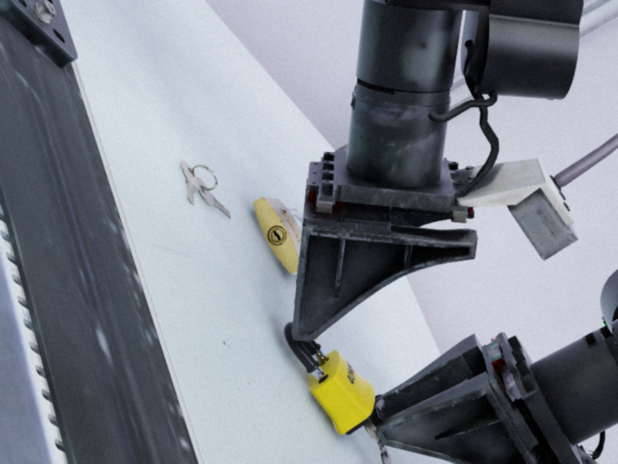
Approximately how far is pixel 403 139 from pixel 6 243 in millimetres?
304

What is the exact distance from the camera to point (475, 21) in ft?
2.75

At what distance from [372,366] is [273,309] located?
8.15 inches

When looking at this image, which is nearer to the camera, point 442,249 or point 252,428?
point 252,428

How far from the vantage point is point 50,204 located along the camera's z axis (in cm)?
66.1

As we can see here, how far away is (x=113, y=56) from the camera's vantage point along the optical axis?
897 millimetres

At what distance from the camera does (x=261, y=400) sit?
811mm

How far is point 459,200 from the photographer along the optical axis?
84.7 cm

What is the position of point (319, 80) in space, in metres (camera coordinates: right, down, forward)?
(0.011, -0.154, 1.503)

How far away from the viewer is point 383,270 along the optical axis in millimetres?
865

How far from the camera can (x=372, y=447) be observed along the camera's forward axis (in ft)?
3.25

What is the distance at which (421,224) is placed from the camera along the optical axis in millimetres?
919

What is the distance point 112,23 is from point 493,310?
0.65 metres

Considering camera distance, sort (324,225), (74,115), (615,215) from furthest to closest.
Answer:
(615,215)
(324,225)
(74,115)

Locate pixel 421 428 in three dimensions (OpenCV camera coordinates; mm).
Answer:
(69, 121, 907)

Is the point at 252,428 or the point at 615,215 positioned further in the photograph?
the point at 615,215

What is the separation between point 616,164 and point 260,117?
0.43 metres
